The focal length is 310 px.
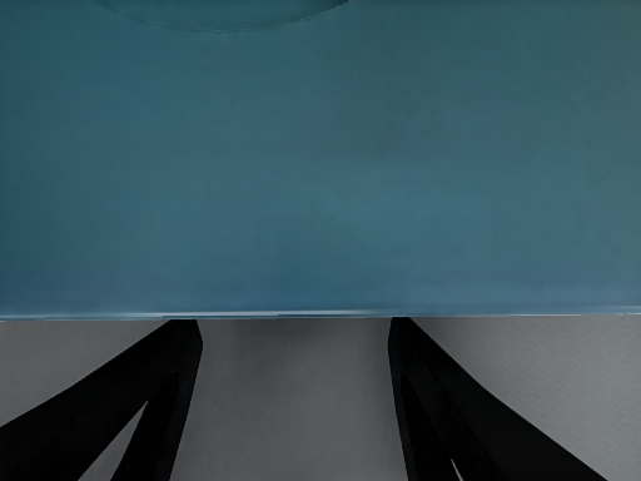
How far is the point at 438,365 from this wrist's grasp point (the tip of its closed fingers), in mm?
42

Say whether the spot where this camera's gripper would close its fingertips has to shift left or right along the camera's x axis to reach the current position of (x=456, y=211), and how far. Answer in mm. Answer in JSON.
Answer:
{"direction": "right", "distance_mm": 26}

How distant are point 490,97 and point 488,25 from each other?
0.038 feet

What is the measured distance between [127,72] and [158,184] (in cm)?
1.8

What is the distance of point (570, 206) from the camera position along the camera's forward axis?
4.3 cm

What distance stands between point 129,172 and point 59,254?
0.047 ft

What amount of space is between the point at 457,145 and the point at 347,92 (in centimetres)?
1.8

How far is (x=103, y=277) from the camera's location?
41 mm

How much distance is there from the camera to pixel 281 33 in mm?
46

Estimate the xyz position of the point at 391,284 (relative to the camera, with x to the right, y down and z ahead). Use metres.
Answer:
(0.009, 0.006, 0.041)

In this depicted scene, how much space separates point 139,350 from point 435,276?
0.06m

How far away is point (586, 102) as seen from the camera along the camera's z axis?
4.5cm

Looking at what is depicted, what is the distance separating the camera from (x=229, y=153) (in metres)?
0.04

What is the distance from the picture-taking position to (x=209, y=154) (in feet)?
0.14

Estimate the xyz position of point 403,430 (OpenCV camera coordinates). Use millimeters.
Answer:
(20, 45, 74)

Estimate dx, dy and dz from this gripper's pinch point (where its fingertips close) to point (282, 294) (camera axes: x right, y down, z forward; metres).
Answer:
(0.002, -0.017, -0.047)

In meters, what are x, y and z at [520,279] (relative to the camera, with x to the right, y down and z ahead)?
(0.027, 0.005, 0.042)

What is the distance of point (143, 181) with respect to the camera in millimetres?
43

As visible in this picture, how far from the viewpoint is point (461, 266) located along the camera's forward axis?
0.04 meters

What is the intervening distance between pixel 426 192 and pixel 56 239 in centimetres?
5.1

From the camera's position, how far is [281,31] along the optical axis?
0.05m
